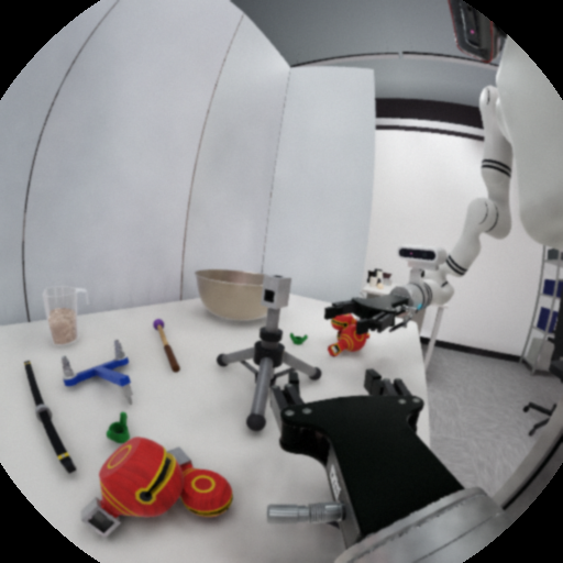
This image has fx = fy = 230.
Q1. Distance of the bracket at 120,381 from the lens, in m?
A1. 0.171

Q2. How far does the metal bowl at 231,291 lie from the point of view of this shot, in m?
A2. 0.444

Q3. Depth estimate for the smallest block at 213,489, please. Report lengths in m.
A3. 0.096

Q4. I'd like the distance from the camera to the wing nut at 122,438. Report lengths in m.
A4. 0.128

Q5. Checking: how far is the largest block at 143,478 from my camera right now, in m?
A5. 0.073

